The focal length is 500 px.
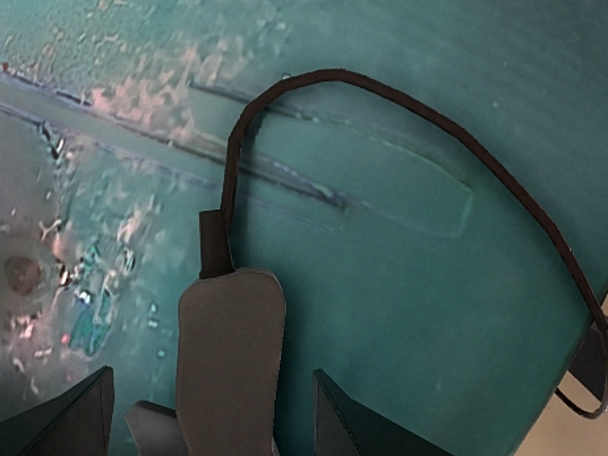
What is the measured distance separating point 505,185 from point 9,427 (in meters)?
0.166

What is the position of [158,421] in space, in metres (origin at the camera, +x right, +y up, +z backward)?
(-0.051, -0.069, -0.164)

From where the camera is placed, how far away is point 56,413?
9.9cm

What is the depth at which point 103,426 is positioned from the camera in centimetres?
12.5

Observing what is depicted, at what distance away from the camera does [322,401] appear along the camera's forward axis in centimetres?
12.6

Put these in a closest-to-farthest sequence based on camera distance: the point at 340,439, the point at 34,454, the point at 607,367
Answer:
the point at 34,454 < the point at 340,439 < the point at 607,367

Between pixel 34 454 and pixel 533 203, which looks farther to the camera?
pixel 533 203

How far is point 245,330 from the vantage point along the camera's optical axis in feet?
0.520

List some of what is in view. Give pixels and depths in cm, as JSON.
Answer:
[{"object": "black power cord", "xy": [500, 175], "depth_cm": 16.5}]

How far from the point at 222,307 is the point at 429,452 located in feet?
0.291

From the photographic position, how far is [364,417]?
10.6cm

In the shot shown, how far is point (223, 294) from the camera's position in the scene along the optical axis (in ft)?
0.517

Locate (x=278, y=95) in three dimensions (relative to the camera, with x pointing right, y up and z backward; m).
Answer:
(-0.008, 0.046, -0.171)

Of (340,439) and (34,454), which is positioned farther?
(340,439)

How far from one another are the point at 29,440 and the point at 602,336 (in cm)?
19.5

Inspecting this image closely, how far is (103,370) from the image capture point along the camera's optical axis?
0.437 feet

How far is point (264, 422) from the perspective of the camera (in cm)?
16.0
